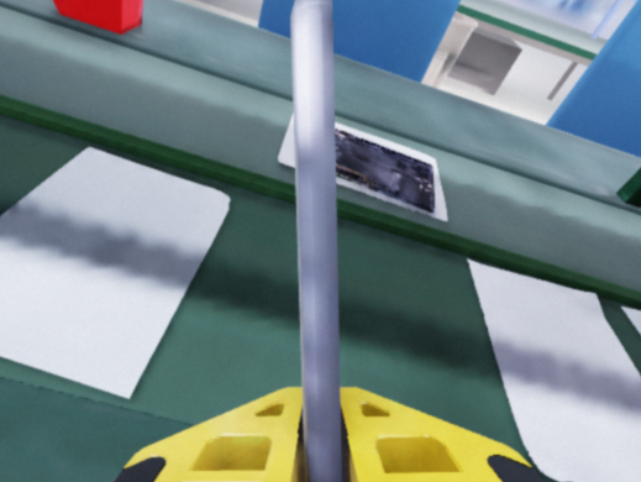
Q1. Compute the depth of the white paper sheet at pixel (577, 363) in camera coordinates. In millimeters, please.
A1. 495mm

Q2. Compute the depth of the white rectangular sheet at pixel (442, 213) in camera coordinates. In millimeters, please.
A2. 646mm

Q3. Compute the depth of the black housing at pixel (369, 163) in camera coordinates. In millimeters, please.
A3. 690mm

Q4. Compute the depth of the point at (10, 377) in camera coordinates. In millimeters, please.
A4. 293mm

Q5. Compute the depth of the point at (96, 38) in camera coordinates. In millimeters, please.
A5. 727mm

